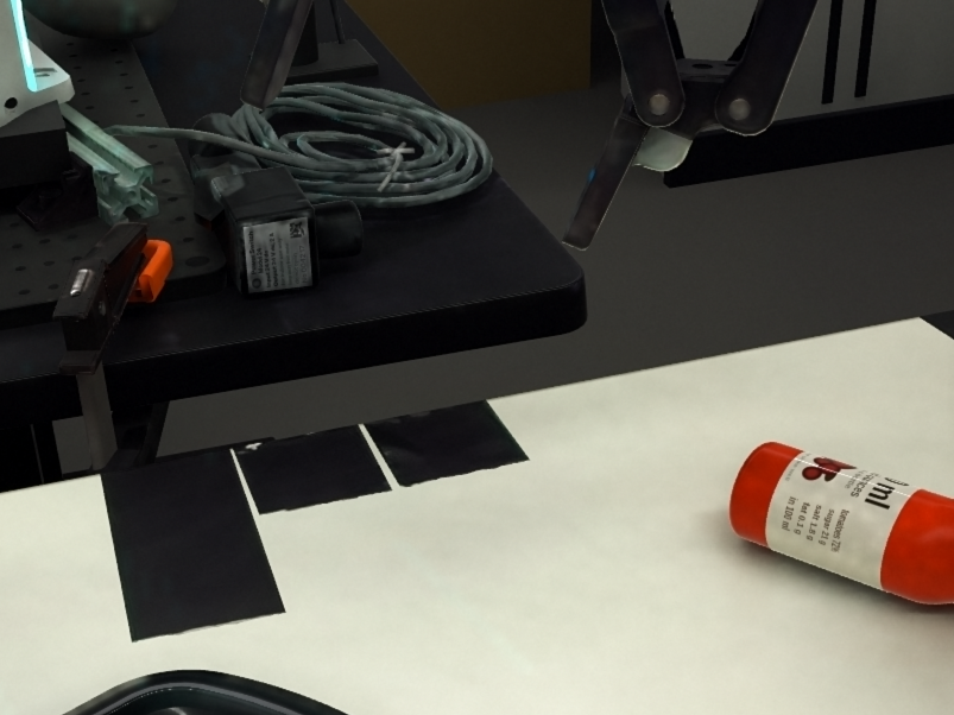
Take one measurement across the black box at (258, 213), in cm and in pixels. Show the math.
Physical size ≈ 7.1 cm
Edges: (195, 219), (355, 205)
Size in the image = √((355 − 195)² + (219 − 205)²) = 161 px
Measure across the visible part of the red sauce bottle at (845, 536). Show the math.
Physical size ≈ 3.3 cm
Edges: (833, 572), (868, 471)
Size in the image = √((868 − 833)² + (572 − 471)²) = 107 px
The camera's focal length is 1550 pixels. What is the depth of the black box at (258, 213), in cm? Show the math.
Distance from the camera = focal length × physical size / size in the image = 1550 × 7.1 / 161 = 68.4 cm
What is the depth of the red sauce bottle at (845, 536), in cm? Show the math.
Distance from the camera = focal length × physical size / size in the image = 1550 × 3.3 / 107 = 47.8 cm
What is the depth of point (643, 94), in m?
0.37
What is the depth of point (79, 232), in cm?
73.5
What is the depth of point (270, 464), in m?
0.57
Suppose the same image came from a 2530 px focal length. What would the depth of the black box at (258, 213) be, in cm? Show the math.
Distance from the camera = focal length × physical size / size in the image = 2530 × 7.1 / 161 = 111.6 cm
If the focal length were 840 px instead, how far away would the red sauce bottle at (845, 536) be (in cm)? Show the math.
Distance from the camera = focal length × physical size / size in the image = 840 × 3.3 / 107 = 25.9 cm
